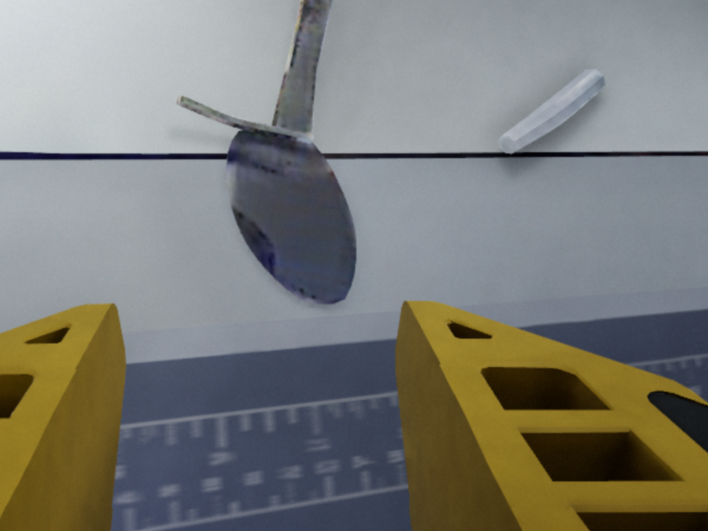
[request] what depth is the white faceted rod @ 522,133 at
Give it in mm.
[reply] 192
[request] Measure the straight-line distance from pixel 312,163 to the white faceted rod @ 522,133. Give it in mm.
[reply] 64
[request] depth of pixel 273,143
Give it in mm.
[reply] 169
[request] Where along the depth axis is pixel 657,103, counting from the camera, in mm?
[reply] 229
[request] From the camera, how far is pixel 312,163, in mm?
[reply] 173
[request] How far is it from pixel 477,341 over to pixel 598,460, in mm?
[reply] 19
[request] How far does the camera sit from pixel 83,64, in mm?
[reply] 150
[request] Give an estimate of the distance between pixel 159,148 and pixel 273,143. Give it in mm.
[reply] 30
